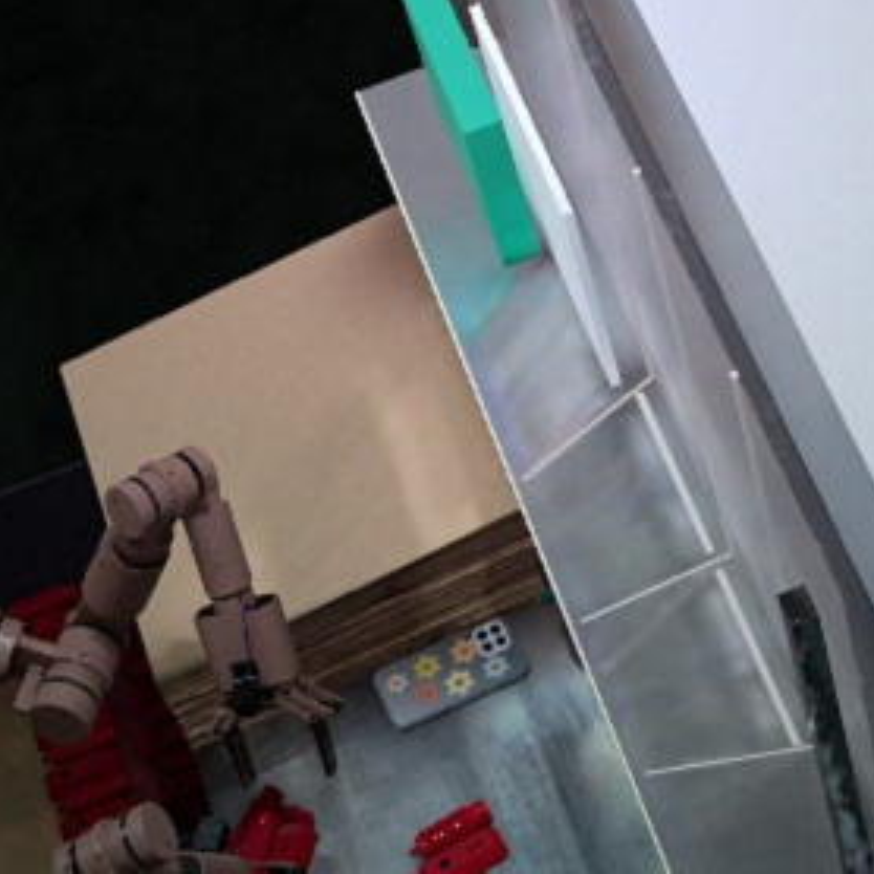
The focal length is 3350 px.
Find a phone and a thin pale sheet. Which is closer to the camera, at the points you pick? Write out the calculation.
Phone: at (416, 677), depth ~ 359.7 cm
Thin pale sheet: at (554, 205), depth ~ 312.6 cm
Compare the depths: 312.6 < 359.7
Closer to the camera: thin pale sheet
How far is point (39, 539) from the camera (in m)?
4.071
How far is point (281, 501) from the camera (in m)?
3.591
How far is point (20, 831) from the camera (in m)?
3.937
